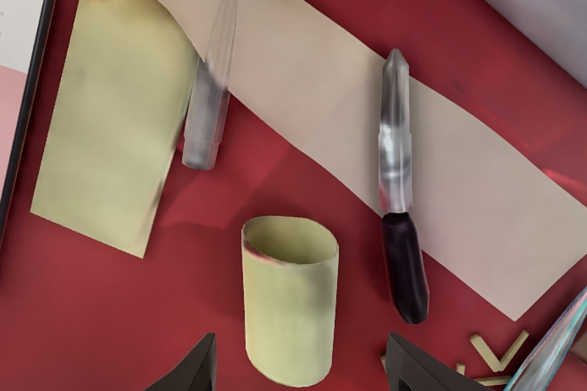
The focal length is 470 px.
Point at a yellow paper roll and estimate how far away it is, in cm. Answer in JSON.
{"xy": [291, 343], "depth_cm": 17.4}
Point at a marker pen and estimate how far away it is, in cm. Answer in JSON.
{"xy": [218, 70], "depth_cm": 16.5}
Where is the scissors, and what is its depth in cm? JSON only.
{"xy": [530, 386], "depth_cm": 21.0}
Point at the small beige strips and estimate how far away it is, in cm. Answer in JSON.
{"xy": [490, 360], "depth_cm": 21.1}
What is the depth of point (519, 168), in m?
0.184
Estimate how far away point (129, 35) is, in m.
0.171
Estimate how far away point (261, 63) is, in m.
0.169
